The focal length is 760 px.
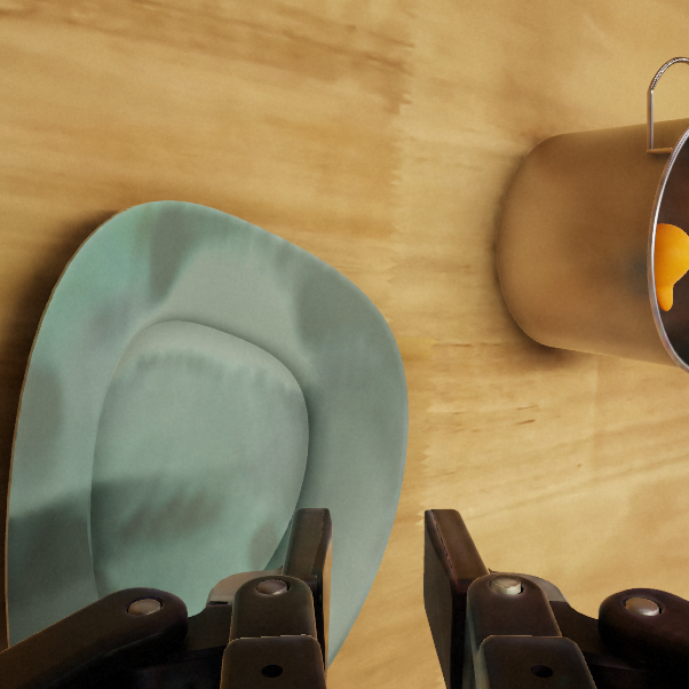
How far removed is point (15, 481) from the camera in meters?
0.17

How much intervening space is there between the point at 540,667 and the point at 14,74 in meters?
0.18

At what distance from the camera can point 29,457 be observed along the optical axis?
17.7cm

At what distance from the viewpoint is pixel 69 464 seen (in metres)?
0.19

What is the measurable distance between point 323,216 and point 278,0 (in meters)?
0.07

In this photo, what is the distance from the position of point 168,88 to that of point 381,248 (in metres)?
0.09

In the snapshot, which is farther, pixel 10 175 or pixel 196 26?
pixel 196 26

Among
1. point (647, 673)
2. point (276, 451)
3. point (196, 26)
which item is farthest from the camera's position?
point (276, 451)

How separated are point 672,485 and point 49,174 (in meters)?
0.35

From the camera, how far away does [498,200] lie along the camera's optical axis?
0.30m

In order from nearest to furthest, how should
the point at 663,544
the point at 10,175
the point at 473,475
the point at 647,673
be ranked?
1. the point at 647,673
2. the point at 10,175
3. the point at 473,475
4. the point at 663,544

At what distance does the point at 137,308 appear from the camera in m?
0.20

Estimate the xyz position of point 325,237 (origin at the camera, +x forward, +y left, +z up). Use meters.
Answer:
(0.249, 0.006, 0.035)

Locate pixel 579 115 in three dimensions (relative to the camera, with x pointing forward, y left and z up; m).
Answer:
(0.324, -0.100, 0.097)

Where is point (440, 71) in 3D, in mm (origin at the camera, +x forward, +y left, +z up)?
(272, -34, 98)

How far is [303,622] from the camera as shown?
10.5 centimetres

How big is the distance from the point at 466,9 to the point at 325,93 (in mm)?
73

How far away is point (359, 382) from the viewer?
244 mm

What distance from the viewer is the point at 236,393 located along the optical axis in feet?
0.76

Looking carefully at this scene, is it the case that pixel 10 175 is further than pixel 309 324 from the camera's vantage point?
No

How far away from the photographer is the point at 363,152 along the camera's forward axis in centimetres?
25.5

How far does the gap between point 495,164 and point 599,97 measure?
0.240ft

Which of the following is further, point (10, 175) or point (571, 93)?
point (571, 93)
